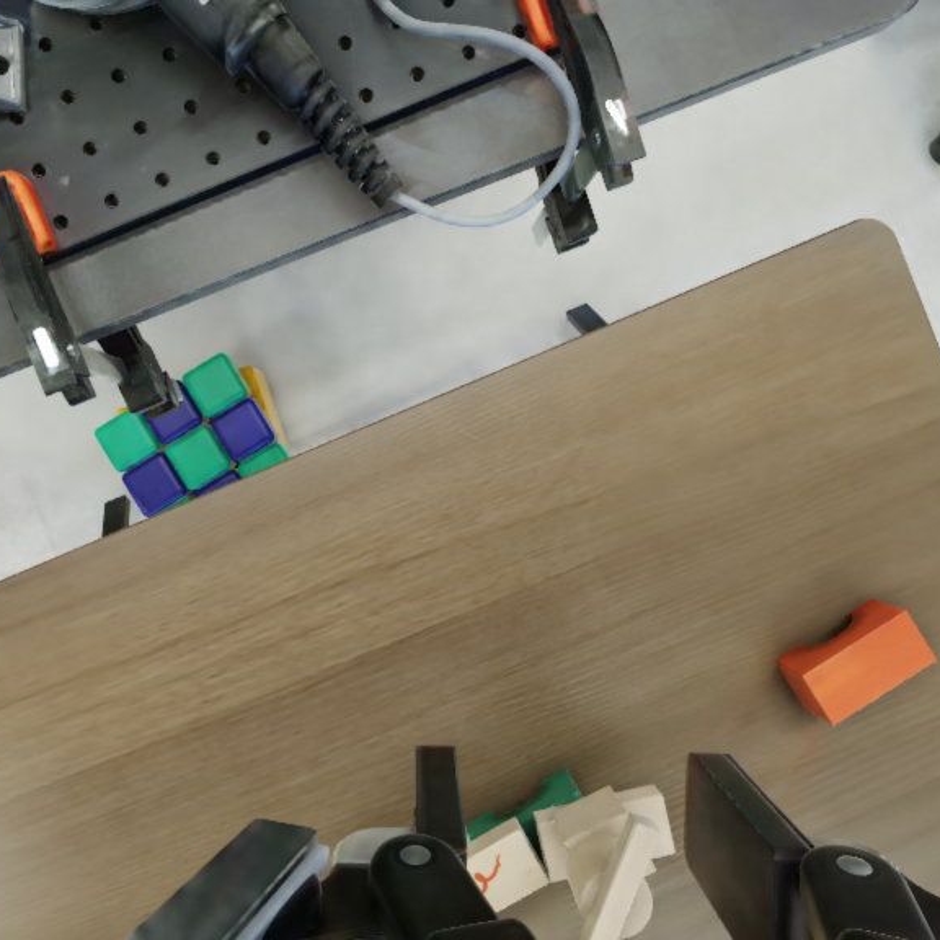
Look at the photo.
Relative to the end effector, the wooden brick located at [619, 875] falls on the right.
Lining up the fingers on the wooden block located at [573, 820] means moving them 4.3 centimeters to the right and 11.0 centimeters down.
From the hand camera's perspective, the upright wooden block located at [596, 849] is offset from the gripper centerline by 10.9 centimeters down.
With respect to the gripper tips, the lateral displacement of the upright wooden block located at [596, 849] is 4.7 centimeters to the right.
Along where the gripper points, the separation between its tips and the wooden block located at [573, 820] is 20.8 centimeters.
Per the wrist feed, pointing the jaws at the wooden brick located at [619, 875] needs a move down.
Relative to the jaws, the side-to-side position of the point at [710, 666] is 12.5 centimeters to the right.
